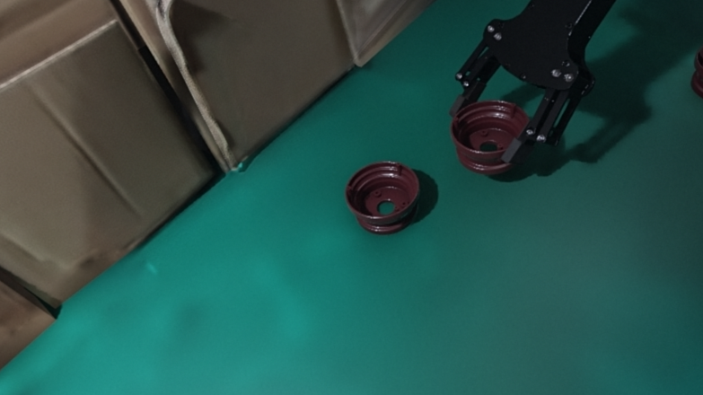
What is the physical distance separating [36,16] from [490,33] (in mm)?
308

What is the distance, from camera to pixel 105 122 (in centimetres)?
37.8

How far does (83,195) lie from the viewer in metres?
0.40

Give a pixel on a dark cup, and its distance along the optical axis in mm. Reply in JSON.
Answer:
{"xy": [469, 128], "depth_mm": 411}

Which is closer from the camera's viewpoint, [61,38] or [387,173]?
[61,38]

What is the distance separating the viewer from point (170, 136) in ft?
1.39

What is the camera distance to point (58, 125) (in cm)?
35.6

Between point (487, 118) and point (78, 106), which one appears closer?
point (78, 106)

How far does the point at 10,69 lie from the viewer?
0.33 meters

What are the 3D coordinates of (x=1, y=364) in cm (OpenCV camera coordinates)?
(-26.9, 12.9, 39.8)

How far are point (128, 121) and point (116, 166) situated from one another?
0.125ft

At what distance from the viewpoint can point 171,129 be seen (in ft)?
1.38

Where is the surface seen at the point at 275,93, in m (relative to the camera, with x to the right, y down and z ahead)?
(-0.071, -0.098, 0.487)

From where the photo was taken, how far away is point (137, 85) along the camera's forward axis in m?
0.38

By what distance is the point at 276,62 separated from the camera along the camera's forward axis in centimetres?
47.4

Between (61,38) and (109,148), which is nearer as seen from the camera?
(61,38)

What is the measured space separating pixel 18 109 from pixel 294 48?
0.23m

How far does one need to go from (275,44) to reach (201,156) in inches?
4.75
